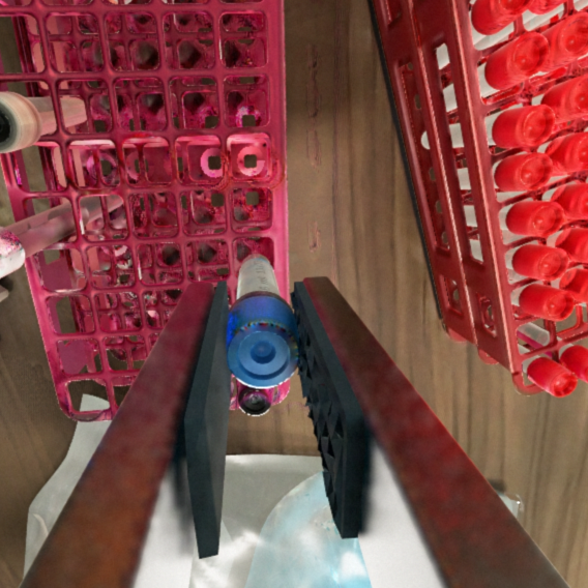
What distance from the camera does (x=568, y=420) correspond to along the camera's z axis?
325 millimetres

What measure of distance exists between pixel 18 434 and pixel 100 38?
24.1cm

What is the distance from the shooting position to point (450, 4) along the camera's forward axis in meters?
0.162

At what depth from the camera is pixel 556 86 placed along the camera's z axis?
168 mm

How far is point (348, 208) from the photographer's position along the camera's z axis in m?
0.245

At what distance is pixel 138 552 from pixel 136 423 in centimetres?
1.5

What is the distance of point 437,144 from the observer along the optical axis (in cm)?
20.7

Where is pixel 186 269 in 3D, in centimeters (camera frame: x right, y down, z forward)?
(-4.7, -1.0, 16.8)

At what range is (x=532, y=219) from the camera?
0.560 ft

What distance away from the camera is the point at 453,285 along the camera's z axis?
0.267 m

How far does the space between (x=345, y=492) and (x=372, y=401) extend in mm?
11

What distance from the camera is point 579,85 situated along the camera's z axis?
0.160 metres

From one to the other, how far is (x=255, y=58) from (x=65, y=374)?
0.586 ft

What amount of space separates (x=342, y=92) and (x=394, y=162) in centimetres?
4.8

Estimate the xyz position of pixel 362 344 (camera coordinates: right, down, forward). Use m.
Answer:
(0.009, 0.007, 0.059)

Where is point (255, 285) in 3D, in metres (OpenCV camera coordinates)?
(-0.011, -0.002, 0.106)

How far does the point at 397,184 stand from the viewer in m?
0.246
